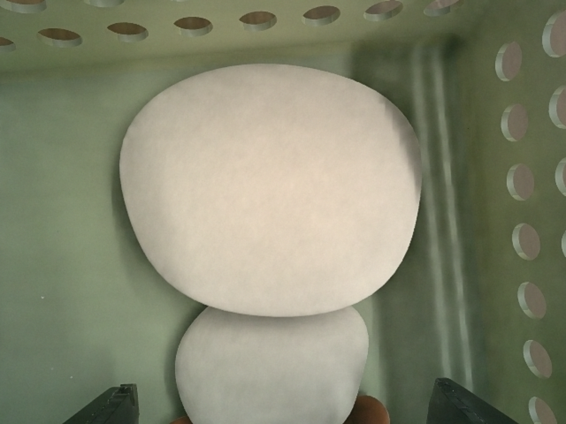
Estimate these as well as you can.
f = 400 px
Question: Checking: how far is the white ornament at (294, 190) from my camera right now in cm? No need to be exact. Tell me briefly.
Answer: Close to 9 cm.

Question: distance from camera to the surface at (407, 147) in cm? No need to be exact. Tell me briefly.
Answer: Depth: 10 cm.

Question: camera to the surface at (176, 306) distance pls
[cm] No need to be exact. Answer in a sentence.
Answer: The surface at (176, 306) sits about 11 cm away.

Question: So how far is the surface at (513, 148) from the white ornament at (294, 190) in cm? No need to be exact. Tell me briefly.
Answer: Straight line: 6 cm.

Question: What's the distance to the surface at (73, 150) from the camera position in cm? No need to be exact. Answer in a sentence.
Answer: I'd say 11 cm.

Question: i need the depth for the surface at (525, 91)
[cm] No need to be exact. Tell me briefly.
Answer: Around 9 cm.

